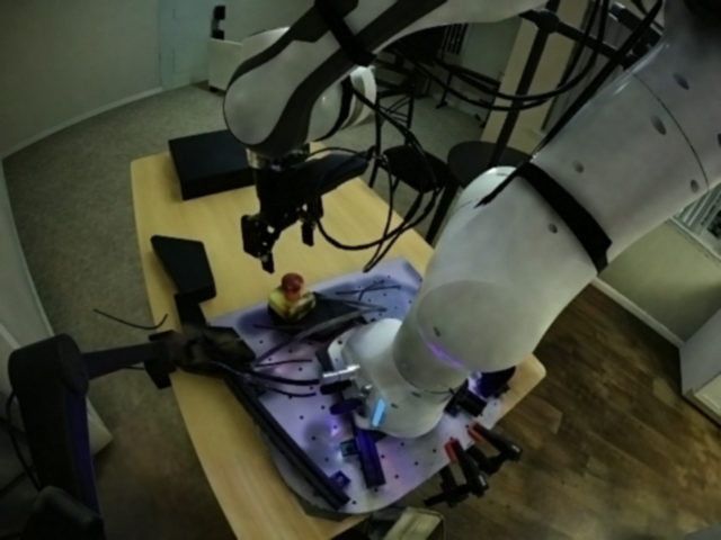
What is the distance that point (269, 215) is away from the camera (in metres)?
0.473

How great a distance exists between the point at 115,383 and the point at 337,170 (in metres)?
1.560

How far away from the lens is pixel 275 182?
17.31 inches

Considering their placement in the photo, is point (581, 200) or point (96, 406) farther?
point (96, 406)

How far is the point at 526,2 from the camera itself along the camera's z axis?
19.5 cm

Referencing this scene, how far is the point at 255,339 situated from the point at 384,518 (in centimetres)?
101.6

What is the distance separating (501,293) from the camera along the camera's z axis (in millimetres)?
208

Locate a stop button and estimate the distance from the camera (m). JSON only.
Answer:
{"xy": [279, 304], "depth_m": 0.611}

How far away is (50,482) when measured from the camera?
0.143 meters

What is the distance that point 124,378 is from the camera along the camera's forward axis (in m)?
1.322

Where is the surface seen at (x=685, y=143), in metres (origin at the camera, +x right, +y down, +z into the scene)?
(0.203, -0.079, 0.139)

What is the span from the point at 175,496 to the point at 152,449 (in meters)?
0.227

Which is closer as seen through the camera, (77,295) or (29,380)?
(29,380)

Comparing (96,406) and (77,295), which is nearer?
(96,406)

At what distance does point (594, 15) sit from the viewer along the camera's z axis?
0.162 metres

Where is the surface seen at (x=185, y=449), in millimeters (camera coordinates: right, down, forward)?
(-727, 745, 1185)

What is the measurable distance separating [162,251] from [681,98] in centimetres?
82.4

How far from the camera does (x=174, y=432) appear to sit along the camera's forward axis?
122.2cm
